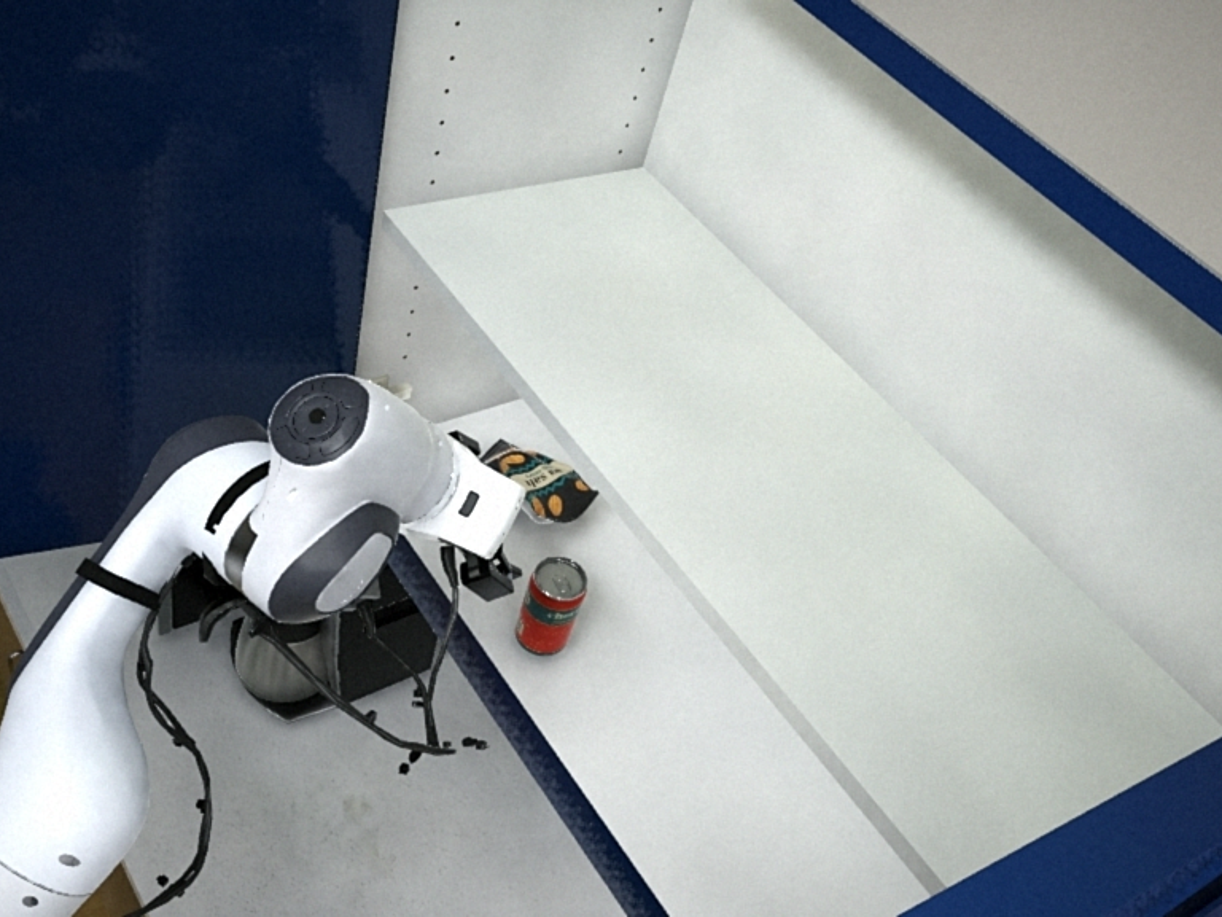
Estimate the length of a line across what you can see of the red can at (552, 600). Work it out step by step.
True size ~ 10.9 cm
Endpoints: (534, 655), (567, 557)
Apparent size = sqrt((567 - 534)**2 + (655 - 557)**2) = 103 px
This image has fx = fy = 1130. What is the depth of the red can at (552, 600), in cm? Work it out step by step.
Depth = focal length * true size / apparent size = 1130 * 10.9 / 103 = 119.6 cm
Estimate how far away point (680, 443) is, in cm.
95.5
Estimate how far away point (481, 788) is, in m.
1.740
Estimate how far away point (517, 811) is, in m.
1.732
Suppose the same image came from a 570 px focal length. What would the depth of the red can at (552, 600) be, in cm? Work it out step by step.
Depth = focal length * true size / apparent size = 570 * 10.9 / 103 = 60.3 cm
